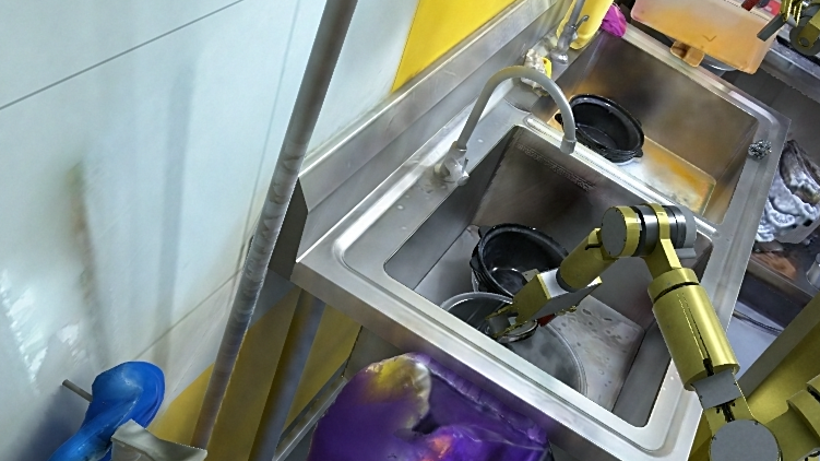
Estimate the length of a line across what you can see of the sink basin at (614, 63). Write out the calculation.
Actual span ≈ 46.5 cm
Edge pixels: (589, 44), (740, 176)
Span in pixels = √((740 - 589)² + (176 - 44)²) = 201 px
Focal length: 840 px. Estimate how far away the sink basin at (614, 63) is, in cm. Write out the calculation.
Depth = focal length · actual span / span in pixels = 840 · 46.5 / 201 = 194.3 cm
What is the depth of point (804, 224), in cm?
251.3
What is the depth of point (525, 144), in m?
1.514
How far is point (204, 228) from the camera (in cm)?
86.0
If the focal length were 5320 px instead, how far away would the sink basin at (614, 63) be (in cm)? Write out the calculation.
Depth = focal length · actual span / span in pixels = 5320 · 46.5 / 201 = 1230.7 cm
